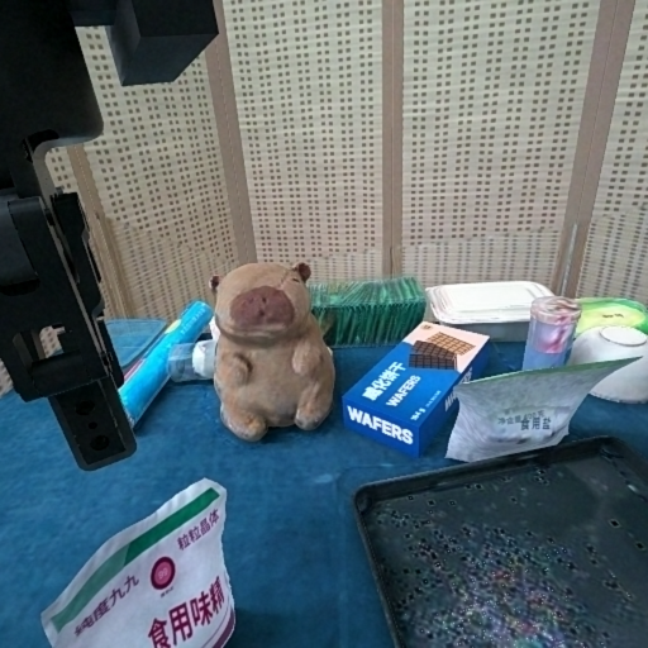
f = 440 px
camera range to the brown capybara figurine at pixel 291,363: 495 millimeters
extra depth of point 257,398 over point 542,491: 73 millimeters
viewer distance to the white bag at pixel 513,409: 406 millimeters
point 609,548 depth from viewpoint: 362 millimeters
measured depth of point 143,42: 143 millimeters
point 308,408 distance to camera: 504 millimeters
nearest pick (point 557,377, point 380,429): point 557,377
